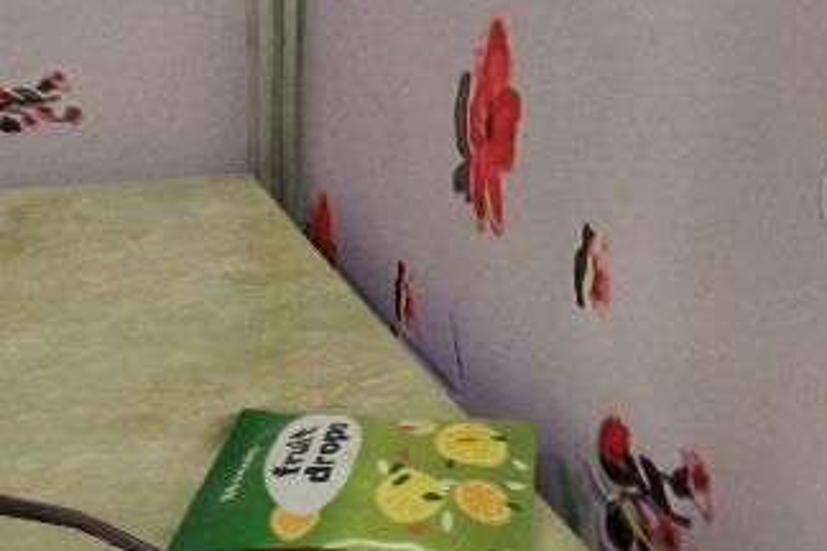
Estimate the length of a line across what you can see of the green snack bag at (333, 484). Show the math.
True size ~ 15.3 cm
Opposite edges: (204, 480), (533, 492)
Apparent size = sqrt((533 - 204)**2 + (492 - 480)**2) = 329 px
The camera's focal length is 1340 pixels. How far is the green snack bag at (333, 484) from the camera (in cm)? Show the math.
Distance from the camera = focal length * true size / apparent size = 1340 * 15.3 / 329 = 62.3 cm
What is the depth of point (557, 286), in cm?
71.0
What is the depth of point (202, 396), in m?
0.716
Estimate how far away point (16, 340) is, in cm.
75.6
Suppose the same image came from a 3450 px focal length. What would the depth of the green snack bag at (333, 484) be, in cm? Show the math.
Distance from the camera = focal length * true size / apparent size = 3450 * 15.3 / 329 = 160.4 cm
